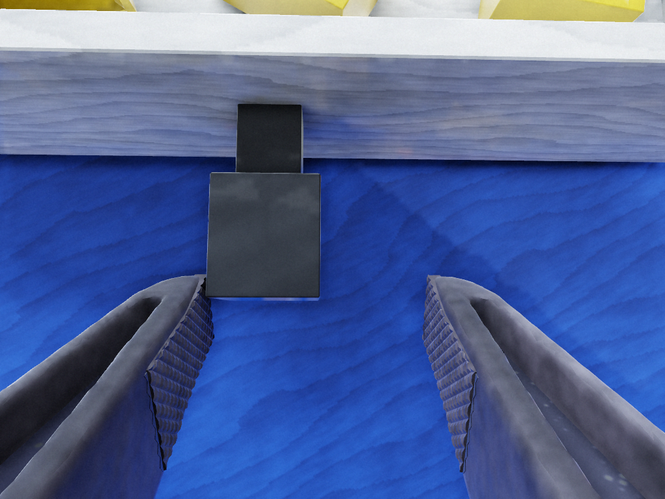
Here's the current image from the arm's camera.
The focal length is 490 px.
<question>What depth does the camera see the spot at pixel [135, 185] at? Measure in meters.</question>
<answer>It's 0.110 meters away.</answer>
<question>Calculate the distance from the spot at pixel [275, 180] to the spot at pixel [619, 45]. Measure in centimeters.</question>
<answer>Just about 4.8 centimeters.</answer>
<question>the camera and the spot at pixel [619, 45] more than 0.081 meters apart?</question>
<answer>No</answer>
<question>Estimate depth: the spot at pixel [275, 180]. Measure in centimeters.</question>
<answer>Roughly 7.1 centimeters from the viewpoint.</answer>
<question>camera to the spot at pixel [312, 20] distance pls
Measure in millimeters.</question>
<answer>Around 62 millimeters.</answer>
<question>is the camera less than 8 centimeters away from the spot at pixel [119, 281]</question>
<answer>No</answer>
